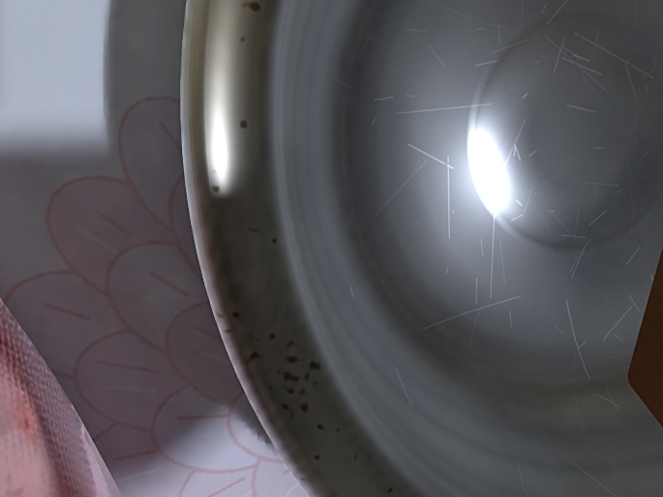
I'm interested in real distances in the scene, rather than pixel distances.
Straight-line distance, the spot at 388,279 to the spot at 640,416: 2.5 inches.
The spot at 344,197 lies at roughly 6.8 inches from the camera.
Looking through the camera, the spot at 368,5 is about 6.7 inches away.
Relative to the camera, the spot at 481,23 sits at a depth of 7.2 inches.
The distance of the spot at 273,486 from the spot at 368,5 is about 3.9 inches.
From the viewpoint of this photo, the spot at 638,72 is 7.6 inches away.
